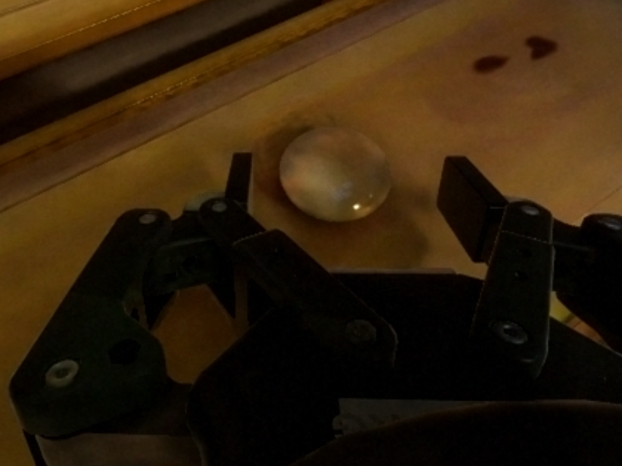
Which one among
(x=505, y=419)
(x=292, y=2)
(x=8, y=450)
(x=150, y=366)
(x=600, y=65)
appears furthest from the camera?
(x=292, y=2)

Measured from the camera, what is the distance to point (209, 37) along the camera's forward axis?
0.46 m

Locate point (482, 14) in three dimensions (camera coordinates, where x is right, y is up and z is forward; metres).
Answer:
(0.098, 0.129, 0.252)

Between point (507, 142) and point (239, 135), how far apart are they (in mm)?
126

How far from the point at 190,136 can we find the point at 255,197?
4.6cm

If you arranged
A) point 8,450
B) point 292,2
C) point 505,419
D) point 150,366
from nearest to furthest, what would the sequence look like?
point 505,419 → point 150,366 → point 8,450 → point 292,2

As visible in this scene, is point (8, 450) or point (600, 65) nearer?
point (8, 450)

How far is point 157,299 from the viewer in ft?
0.39

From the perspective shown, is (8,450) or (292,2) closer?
(8,450)

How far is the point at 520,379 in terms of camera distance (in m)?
0.08

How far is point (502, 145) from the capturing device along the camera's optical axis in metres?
0.21

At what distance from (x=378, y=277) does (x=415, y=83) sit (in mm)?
156

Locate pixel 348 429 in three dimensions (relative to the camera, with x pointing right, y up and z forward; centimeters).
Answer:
(0.5, -2.8, 7.0)

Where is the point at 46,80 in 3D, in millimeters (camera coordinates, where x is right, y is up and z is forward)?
(-249, 144, 381)

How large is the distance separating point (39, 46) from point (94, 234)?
10.3cm

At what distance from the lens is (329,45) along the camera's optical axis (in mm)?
239

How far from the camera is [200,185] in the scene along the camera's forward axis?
7.53 inches

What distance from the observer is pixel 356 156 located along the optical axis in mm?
176

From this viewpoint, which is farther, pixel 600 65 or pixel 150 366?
pixel 600 65

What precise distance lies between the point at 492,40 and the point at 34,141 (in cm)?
25.5

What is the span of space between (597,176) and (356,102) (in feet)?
0.37

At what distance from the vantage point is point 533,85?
0.755 feet

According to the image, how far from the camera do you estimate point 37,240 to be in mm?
175
